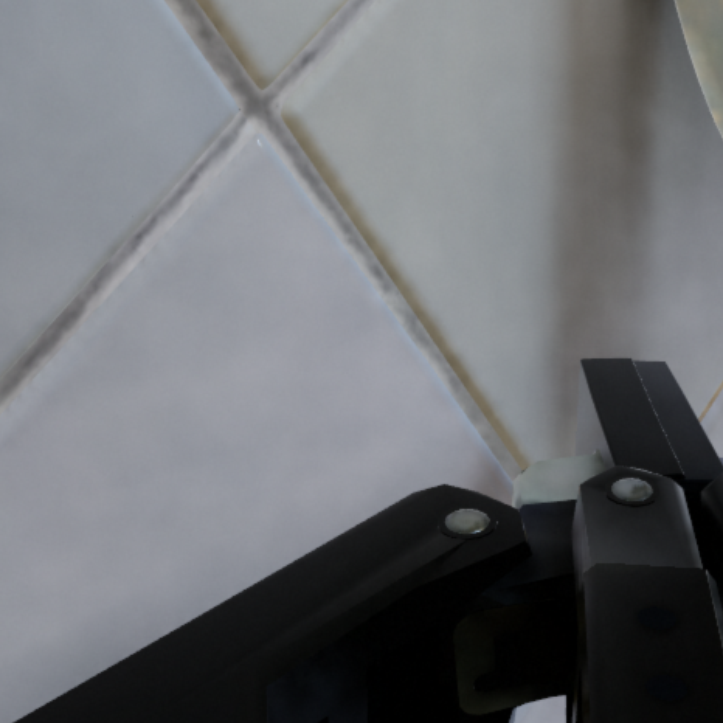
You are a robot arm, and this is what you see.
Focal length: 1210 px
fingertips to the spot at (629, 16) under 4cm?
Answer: No.
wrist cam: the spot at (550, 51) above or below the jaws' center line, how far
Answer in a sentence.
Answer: In the gripper frame, the vertical correction needed to align with the spot at (550, 51) is 5.1cm up.
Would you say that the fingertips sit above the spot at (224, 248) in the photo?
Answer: No.
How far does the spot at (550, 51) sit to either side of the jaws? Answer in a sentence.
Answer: The left/right gap between the gripper fingers and the spot at (550, 51) measures 1.1cm left.
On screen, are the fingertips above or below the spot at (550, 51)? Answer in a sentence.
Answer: The fingertips appear below the spot at (550, 51) in the photo.
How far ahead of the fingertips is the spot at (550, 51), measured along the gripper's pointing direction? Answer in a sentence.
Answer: Measured along the approach axis, the fingertips are short of the spot at (550, 51) by 1.2cm.
